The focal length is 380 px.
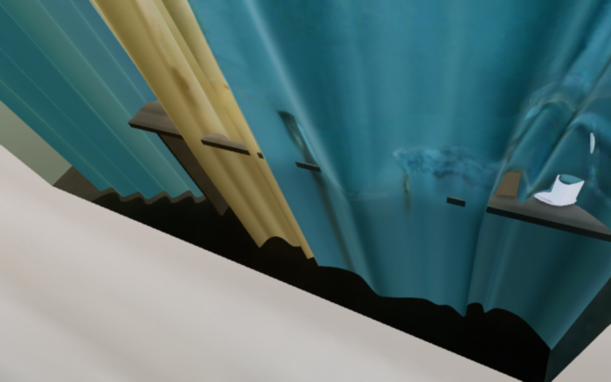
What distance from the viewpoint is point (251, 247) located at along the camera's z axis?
1913 mm

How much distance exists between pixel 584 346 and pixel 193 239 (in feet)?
5.547

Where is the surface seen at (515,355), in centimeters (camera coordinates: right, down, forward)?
(73.6, 57.4, 134.4)

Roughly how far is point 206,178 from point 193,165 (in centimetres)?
11.6

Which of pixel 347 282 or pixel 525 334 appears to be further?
pixel 347 282

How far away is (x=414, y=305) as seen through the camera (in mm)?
1537

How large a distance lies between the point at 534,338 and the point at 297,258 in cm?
98.2

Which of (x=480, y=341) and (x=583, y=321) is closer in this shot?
(x=583, y=321)

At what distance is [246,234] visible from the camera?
197.3 centimetres

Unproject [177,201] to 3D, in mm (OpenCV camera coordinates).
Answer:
(-747, 63, 2248)

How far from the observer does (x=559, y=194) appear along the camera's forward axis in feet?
2.695

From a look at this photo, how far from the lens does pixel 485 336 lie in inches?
55.31

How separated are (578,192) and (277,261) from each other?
1.282 metres

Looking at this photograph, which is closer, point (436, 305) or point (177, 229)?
point (436, 305)

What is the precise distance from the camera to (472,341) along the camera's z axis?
1.405 meters

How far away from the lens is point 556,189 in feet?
2.697

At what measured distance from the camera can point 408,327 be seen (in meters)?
1.493

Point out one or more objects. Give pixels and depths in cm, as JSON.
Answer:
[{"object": "brown cardboard box", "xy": [506, 189], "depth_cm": 88.6}]
